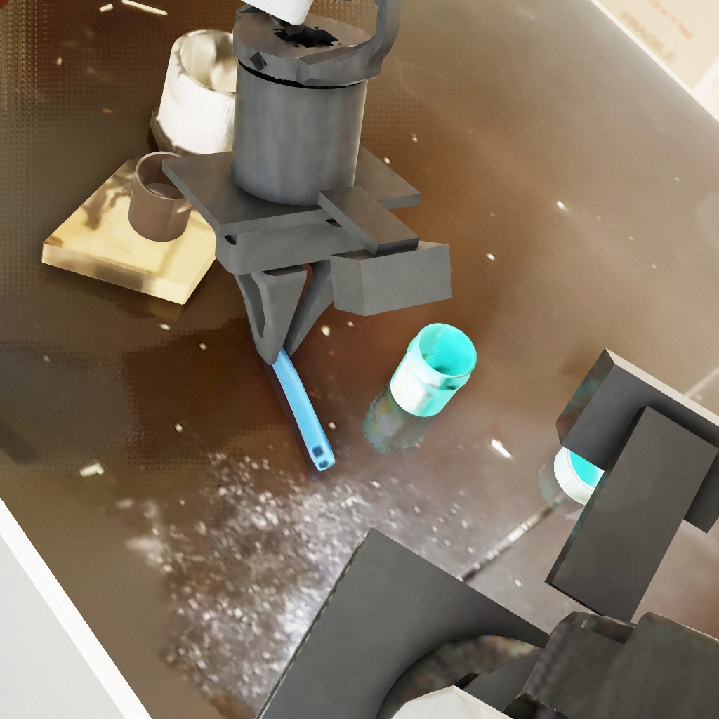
Camera-to-turquoise jar at (438, 368) range in cm? Reply in plain English.
Around 53.6 cm.

Camera-to-point (269, 196) range in cm? Reply in plain English.
Around 44.2 cm.

Camera-to-point (272, 58) range in cm? Reply in plain English.
Around 40.5 cm.

